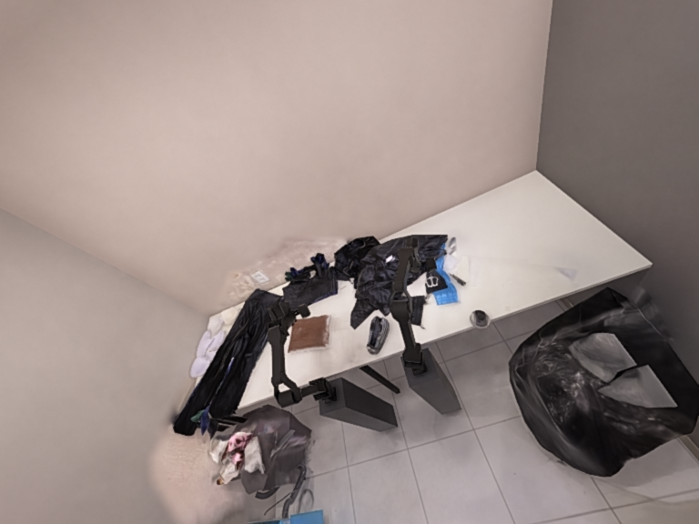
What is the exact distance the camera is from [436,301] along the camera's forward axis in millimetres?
1347

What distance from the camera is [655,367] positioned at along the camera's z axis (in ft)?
3.73

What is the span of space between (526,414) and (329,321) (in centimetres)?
123.8

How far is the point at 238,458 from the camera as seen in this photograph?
5.165ft

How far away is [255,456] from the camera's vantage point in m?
1.54

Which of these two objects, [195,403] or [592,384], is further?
[195,403]

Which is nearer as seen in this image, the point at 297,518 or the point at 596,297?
the point at 596,297

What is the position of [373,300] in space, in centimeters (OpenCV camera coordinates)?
(13.3, 21.3, 145.7)

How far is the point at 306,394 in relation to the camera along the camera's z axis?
3.565 feet

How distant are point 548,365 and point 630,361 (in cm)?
28.6

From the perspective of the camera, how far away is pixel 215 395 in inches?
62.96

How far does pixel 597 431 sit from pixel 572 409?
4.83 inches

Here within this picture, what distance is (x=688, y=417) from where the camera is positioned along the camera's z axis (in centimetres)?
107.0

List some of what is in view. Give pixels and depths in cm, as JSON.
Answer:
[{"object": "grey sheet", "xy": [602, 359], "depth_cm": 113.3}]

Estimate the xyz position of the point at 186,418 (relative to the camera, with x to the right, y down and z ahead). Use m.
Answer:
(-0.953, 0.910, 1.544)

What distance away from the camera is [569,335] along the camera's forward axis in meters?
1.33

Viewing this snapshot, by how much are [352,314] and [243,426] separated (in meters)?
1.07
